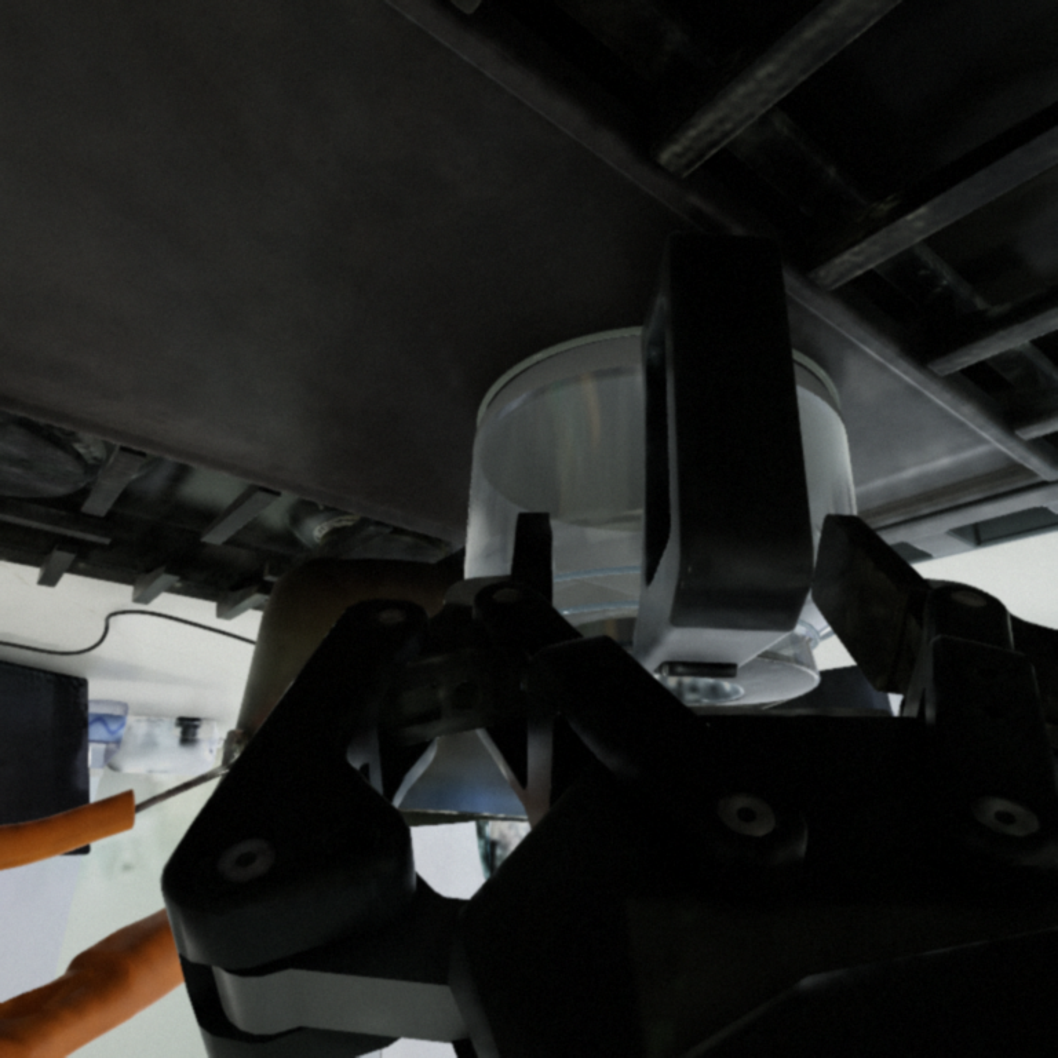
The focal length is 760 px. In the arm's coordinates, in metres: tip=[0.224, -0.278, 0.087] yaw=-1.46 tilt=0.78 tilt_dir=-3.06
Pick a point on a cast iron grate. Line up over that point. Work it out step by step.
Cast iron grate: at (714, 115)
Where the gripper would land: (669, 343)
Gap right in the image ≈ 0.000 m
Gap up in the image ≈ 0.052 m
Image right, in the arm's axes = (cos(yaw), sin(yaw)) = (cos(-1.46), sin(-1.46)) = (0.111, -0.994)
Image up, in the arm's axes = (-sin(yaw), cos(yaw)) = (0.994, 0.111)
Move = gap right × image right + gap up × image up = 0.000 × (0.111, -0.994) + 0.052 × (0.994, 0.111) = (0.052, 0.006) m
Goal = tip + move = (0.224, -0.278) + (0.052, 0.006) = (0.276, -0.272) m
Distance to move = √(0.052² + 0.006²) = 0.052 m
Already lined up (within 0.02 m)? 0.052 ≥ 0.02, so no
